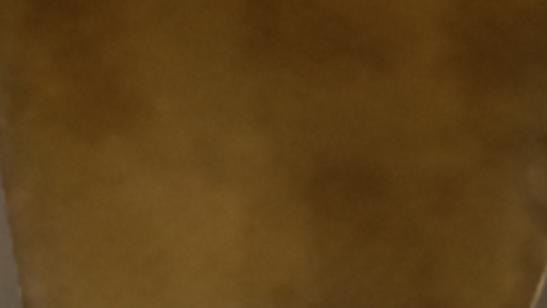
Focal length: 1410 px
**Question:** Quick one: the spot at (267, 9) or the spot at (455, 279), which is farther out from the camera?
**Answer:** The spot at (455, 279).

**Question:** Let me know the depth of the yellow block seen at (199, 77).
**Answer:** 115 millimeters.

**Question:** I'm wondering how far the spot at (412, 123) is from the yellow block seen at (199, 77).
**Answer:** 18 millimeters.

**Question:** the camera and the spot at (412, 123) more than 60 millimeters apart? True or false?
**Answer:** True.

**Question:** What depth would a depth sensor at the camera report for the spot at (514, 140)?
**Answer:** 117 millimeters.

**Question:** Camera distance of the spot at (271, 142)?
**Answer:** 120 millimeters.

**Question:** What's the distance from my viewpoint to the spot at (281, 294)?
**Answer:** 136 millimeters.

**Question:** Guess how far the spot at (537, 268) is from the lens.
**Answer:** 132 millimeters.

